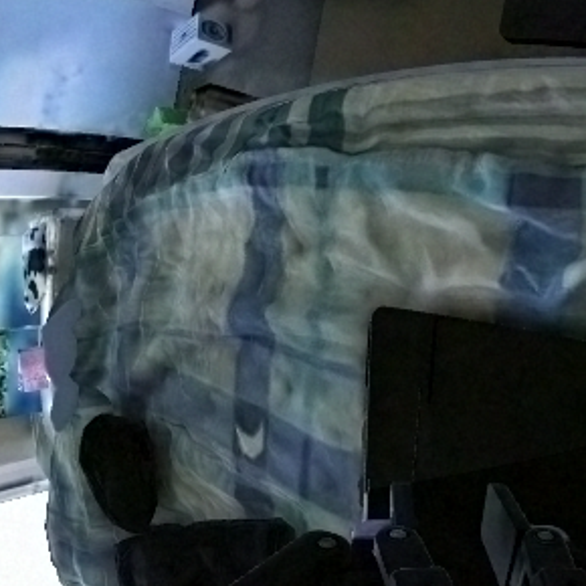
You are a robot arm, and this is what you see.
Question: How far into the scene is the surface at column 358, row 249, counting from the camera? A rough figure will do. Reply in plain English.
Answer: The distance between the lens and the surface at column 358, row 249 is 16 in.

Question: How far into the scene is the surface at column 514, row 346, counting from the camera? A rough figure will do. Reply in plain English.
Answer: The distance between the lens and the surface at column 514, row 346 is 12 in.

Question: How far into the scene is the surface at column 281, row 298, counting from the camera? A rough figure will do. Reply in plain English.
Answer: The distance between the lens and the surface at column 281, row 298 is 19 in.

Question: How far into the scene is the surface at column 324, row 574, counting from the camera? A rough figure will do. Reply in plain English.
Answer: The distance between the lens and the surface at column 324, row 574 is 4 in.

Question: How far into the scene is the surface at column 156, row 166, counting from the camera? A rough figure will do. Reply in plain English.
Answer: The distance between the lens and the surface at column 156, row 166 is 27 in.

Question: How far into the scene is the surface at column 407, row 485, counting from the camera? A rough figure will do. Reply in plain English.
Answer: The distance between the lens and the surface at column 407, row 485 is 6 in.

